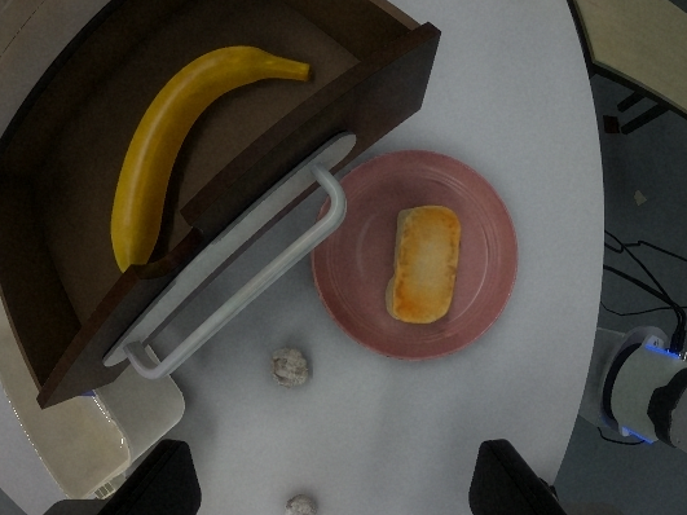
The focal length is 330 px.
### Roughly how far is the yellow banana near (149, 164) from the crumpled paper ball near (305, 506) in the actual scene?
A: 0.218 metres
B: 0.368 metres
B

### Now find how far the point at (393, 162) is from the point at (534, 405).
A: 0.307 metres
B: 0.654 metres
A

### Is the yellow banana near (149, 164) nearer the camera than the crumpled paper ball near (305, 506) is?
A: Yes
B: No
A

